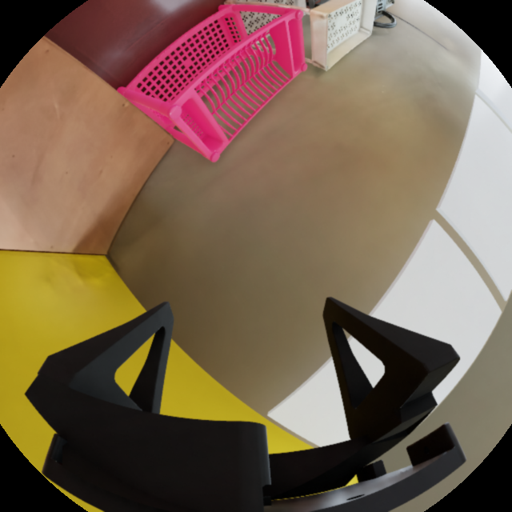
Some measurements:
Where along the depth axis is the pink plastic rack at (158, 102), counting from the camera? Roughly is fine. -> 30 centimeters
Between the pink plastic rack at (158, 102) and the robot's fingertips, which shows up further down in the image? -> The robot's fingertips
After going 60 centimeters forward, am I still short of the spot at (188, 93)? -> No
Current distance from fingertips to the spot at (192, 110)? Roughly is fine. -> 45 centimeters
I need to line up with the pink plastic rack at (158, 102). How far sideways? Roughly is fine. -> Left: 17 centimeters
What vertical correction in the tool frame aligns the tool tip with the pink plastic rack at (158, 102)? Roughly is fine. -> Up: 21 centimeters
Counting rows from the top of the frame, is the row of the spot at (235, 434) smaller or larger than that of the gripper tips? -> Larger
